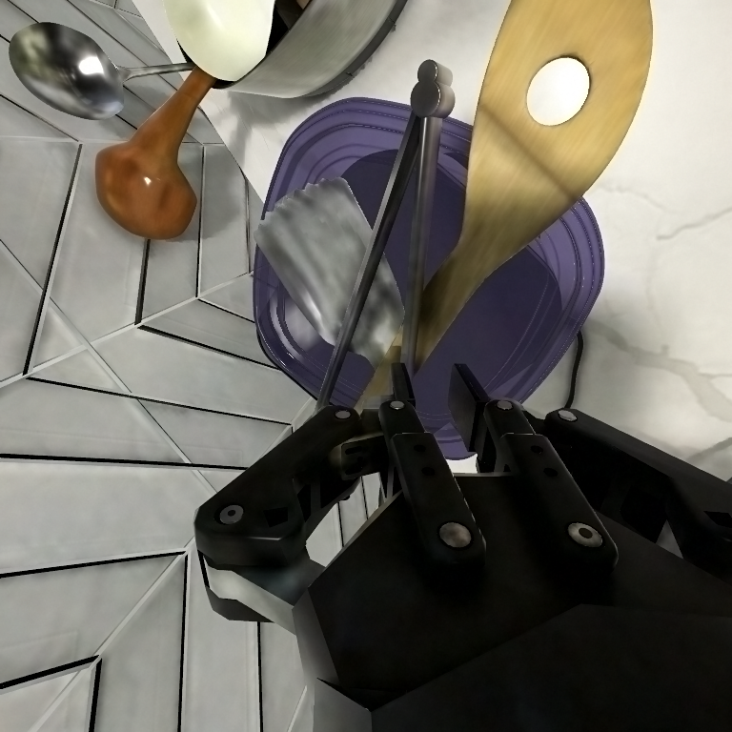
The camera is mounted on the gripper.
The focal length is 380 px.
Please identify which of the steel ladle at <66, 81> and pixel <664, 396> is nearest the camera.

the steel ladle at <66, 81>

600 millimeters — is the orange-brown ladle at <148, 208> closer than that to the camera? Reply YES or NO.

YES

Pixel <725, 135> or pixel <517, 702>: which one is nearer the camera?

pixel <517, 702>

